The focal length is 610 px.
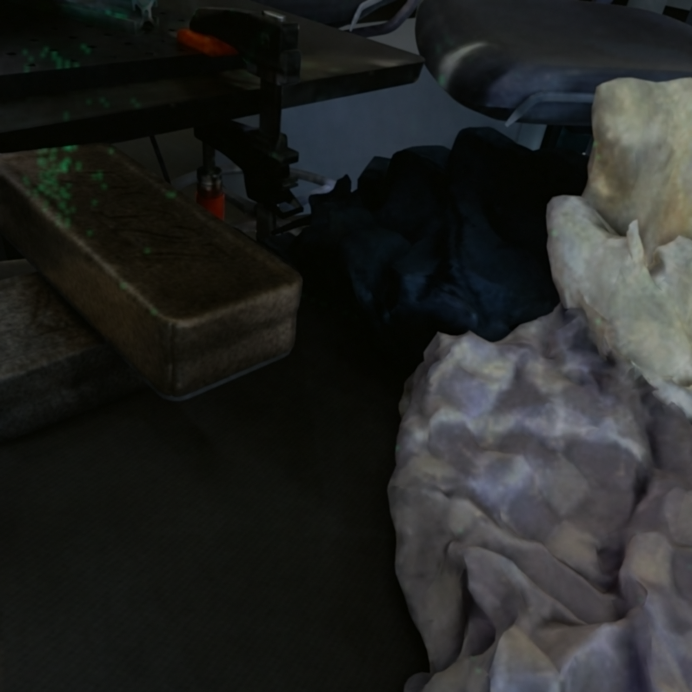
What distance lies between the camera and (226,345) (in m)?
0.178

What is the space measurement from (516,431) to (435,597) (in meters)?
0.058

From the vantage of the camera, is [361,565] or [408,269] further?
[408,269]

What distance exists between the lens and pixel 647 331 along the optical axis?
0.184 meters

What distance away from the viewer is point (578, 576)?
0.155m

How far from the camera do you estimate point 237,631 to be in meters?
0.156

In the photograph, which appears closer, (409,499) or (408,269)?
(409,499)

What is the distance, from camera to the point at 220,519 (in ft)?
0.597

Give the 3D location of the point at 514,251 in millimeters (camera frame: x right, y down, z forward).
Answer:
(61, -34, 220)

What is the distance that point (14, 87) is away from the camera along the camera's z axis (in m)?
0.335

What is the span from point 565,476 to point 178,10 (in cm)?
56.4

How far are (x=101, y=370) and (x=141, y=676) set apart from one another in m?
0.097

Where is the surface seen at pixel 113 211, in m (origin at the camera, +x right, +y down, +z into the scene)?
(-0.078, -0.045, 0.205)

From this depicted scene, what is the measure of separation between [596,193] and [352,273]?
86 millimetres

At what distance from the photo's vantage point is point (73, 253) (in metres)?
0.187

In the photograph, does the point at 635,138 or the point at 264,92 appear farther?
the point at 264,92

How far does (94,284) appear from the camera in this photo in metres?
0.184
